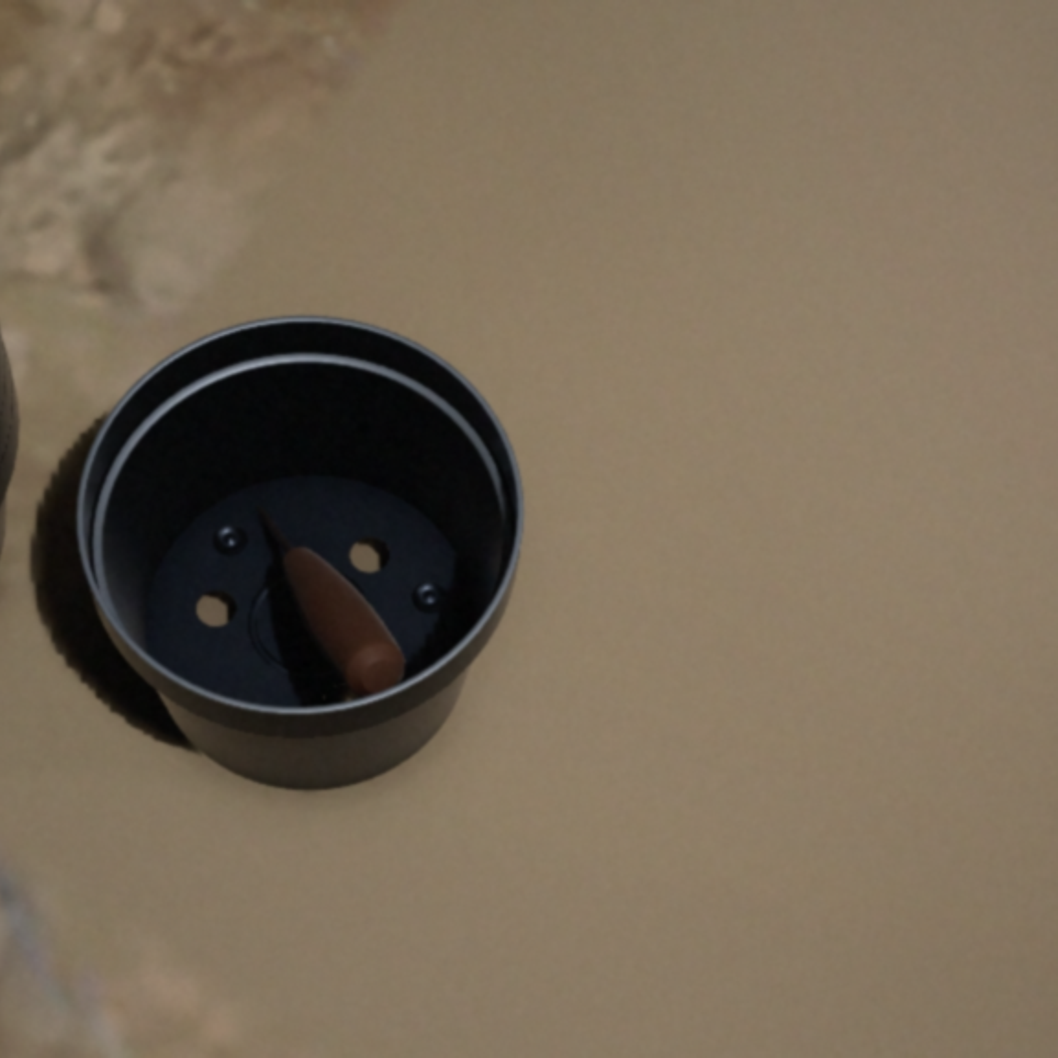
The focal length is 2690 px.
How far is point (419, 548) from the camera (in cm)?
94.4
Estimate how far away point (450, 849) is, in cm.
91.3
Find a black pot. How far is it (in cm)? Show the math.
Pixel: (311, 399)
Opposite edges: (185, 736), (402, 336)
Size in pixels = √((402 - 185)² + (736 - 336)²) = 455 px
True size ≈ 15.1 cm
Depth = focal length · true size / size in pixels = 2690 · 15.1 / 455 = 89.3 cm
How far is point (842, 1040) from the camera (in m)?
0.88
